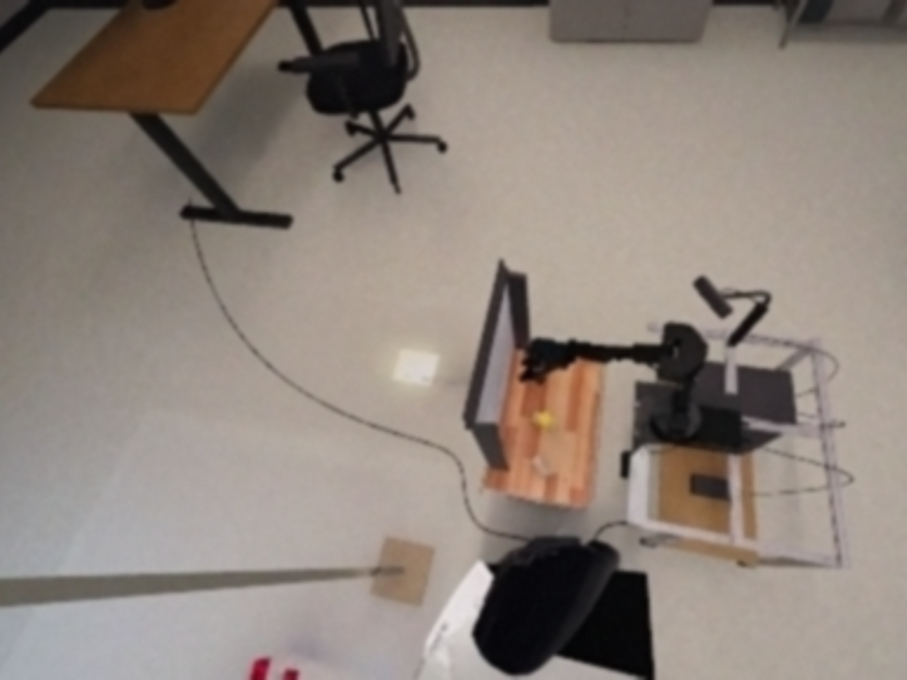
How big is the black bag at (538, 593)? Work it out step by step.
Physical size ≈ 32.2 cm
Edge pixels: (491, 665), (576, 538)
Apparent size = √((576 − 491)² + (665 − 538)²) = 153 px
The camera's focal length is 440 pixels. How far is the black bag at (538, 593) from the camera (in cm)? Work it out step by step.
Depth = focal length × physical size / apparent size = 440 × 32.2 / 153 = 92.6 cm
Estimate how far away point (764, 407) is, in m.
1.152
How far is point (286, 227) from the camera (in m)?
2.260
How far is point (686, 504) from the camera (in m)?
1.340
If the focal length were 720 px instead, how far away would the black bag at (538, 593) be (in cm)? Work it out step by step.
Depth = focal length × physical size / apparent size = 720 × 32.2 / 153 = 151.5 cm
